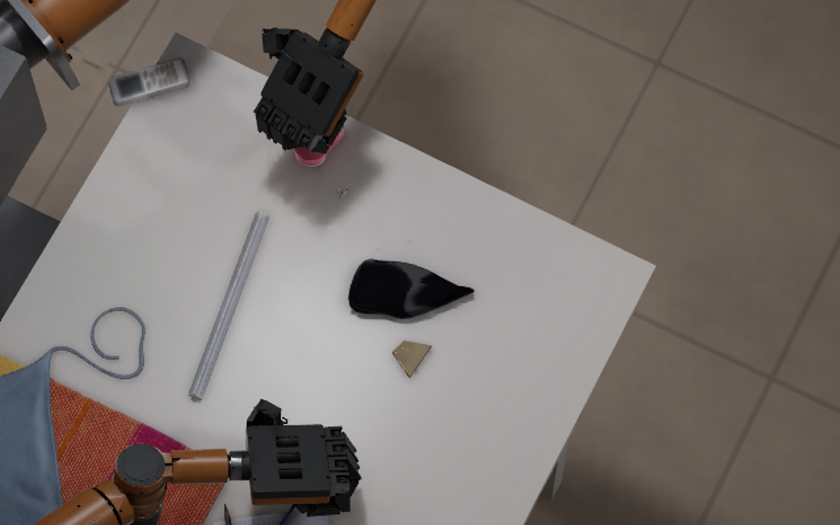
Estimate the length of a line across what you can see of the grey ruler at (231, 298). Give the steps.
Actual size ≈ 33.0 cm
Edges: (194, 397), (264, 211)
Apparent size = √((264 - 194)² + (397 - 211)²) = 199 px
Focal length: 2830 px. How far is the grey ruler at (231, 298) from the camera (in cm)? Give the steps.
Depth = focal length · actual size / apparent size = 2830 · 33.0 / 199 = 469.3 cm
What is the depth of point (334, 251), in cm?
457.4
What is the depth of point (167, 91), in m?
4.661
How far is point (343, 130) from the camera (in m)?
4.631
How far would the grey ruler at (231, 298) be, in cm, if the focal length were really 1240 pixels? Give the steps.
Depth = focal length · actual size / apparent size = 1240 · 33.0 / 199 = 205.6 cm
